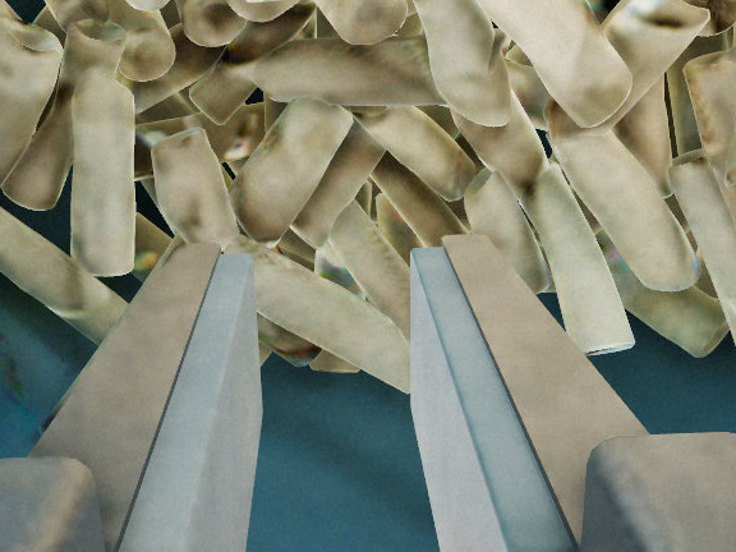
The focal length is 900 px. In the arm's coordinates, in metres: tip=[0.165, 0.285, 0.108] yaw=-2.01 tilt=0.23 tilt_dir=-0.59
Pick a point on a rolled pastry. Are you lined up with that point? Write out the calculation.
Rolled pastry: at (639, 199)
Where the gripper would land: (312, 246)
Error right in the picture ≈ 0.056 m
Error up in the picture ≈ 0.010 m
Picture right, in the arm's axes = (cos(yaw), sin(yaw)) = (cos(-2.01), sin(-2.01)) = (-0.425, -0.905)
Picture up, in the arm's axes = (-sin(yaw), cos(yaw)) = (0.905, -0.425)
Move = error right * picture right + error up * picture up = 0.056 * (-0.425, -0.905) + 0.010 * (0.905, -0.425) = (-0.015, -0.055) m
New position = tip + move = (0.165, 0.285) + (-0.015, -0.055) = (0.150, 0.230) m
Length of the move = sqrt((-0.015)^2 + (-0.055)^2) = 0.057 m
Lined up (within 0.02 m)? 0.057 >= 0.02, so no
